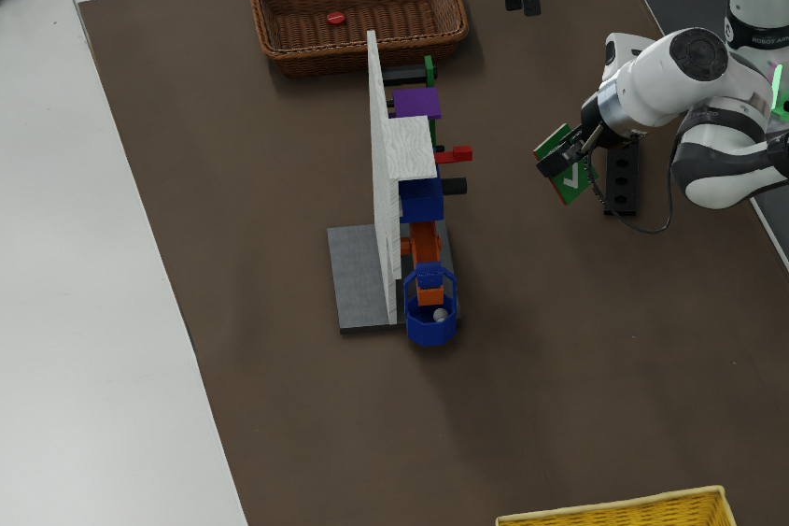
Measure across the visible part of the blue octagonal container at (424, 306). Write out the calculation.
Actual size ≈ 6.7 cm
Edges: (404, 307), (456, 306)
Apparent size = sqrt((456 - 404)^2 + (307 - 306)^2) = 52 px
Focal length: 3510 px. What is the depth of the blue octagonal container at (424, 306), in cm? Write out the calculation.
Distance = focal length * actual size / apparent size = 3510 * 6.7 / 52 = 452.2 cm
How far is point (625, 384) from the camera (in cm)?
450.9
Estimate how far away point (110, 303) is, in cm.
466.5
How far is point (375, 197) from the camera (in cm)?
464.4
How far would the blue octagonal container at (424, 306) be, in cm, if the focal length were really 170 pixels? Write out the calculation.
Distance = focal length * actual size / apparent size = 170 * 6.7 / 52 = 21.9 cm
